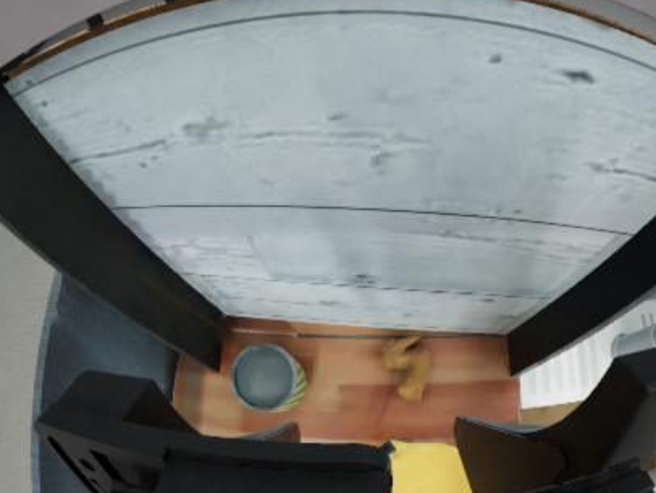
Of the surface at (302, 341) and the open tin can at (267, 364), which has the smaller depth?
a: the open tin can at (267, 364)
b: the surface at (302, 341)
a

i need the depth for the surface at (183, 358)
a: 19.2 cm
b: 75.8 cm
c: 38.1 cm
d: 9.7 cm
c

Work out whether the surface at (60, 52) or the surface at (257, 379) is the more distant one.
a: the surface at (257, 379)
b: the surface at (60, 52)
a

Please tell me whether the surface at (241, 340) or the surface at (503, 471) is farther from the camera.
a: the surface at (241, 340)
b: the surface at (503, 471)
a

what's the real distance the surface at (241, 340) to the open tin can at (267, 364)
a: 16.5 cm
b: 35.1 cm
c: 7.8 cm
c

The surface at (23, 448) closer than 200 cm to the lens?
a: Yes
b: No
a

